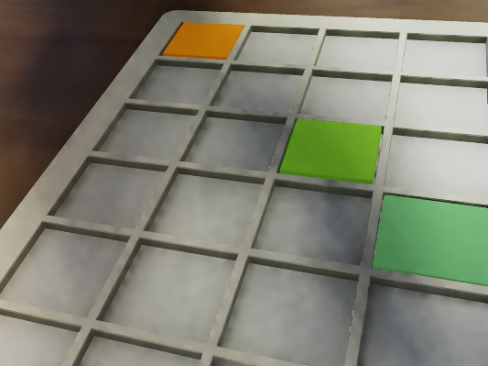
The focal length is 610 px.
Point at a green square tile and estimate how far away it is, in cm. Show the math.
Location: (306, 157)
Opposite edges: (288, 144), (377, 155)
Size in the image = √((377 − 288)² + (155 − 144)²) = 90 px
Real size ≈ 2.6 cm
Depth = focal length × real size / size in the image = 610 × 2.6 / 90 = 17.6 cm
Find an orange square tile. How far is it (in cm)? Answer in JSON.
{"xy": [218, 36], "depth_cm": 24.2}
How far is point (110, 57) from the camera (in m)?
0.251
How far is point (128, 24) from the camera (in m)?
0.272
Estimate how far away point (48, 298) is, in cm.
15.5
